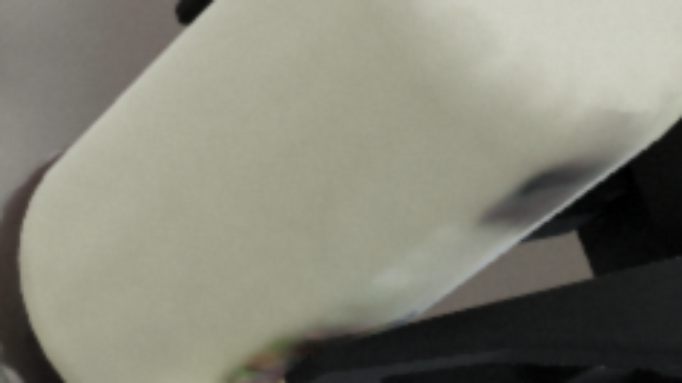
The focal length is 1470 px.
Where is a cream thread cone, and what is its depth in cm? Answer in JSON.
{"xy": [309, 197], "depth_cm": 21.6}
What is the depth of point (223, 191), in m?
0.227
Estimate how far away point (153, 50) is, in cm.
162.7
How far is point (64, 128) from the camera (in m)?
1.531
